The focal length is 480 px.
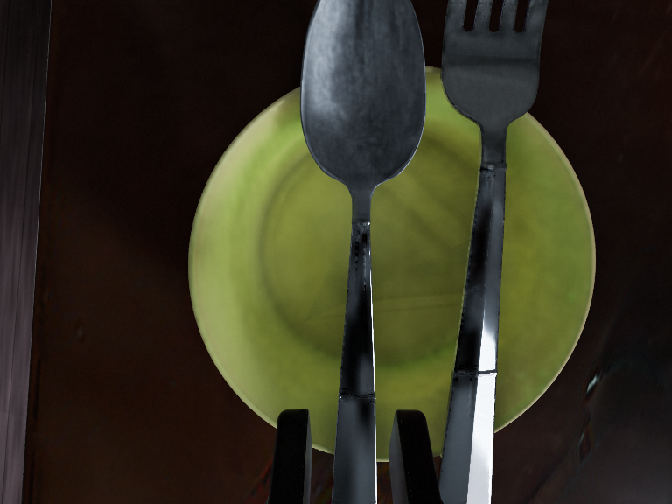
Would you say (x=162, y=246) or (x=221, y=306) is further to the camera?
(x=162, y=246)

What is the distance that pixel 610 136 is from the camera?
0.593 ft

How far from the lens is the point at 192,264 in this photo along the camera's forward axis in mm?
141

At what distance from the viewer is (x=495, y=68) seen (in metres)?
0.130

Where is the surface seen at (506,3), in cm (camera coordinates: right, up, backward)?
(4.5, 6.5, -12.6)

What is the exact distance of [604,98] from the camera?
17.8cm

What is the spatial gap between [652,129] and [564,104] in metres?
0.034

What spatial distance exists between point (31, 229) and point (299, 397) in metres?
0.997

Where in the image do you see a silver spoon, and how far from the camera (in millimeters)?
[360, 68], 130 millimeters

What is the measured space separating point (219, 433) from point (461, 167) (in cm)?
14.7

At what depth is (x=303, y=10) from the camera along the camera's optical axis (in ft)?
0.572

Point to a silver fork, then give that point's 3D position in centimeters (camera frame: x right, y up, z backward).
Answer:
(489,69), at (4.2, 4.9, -13.0)

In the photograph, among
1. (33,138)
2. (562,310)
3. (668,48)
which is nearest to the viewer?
(562,310)

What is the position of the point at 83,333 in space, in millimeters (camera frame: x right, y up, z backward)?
(-103, -34, -197)

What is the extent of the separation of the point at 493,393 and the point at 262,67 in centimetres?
13.7

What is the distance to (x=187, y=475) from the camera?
208 millimetres

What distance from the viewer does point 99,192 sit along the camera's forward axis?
0.187 m

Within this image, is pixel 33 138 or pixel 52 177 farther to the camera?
pixel 33 138

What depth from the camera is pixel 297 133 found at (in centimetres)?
15.7
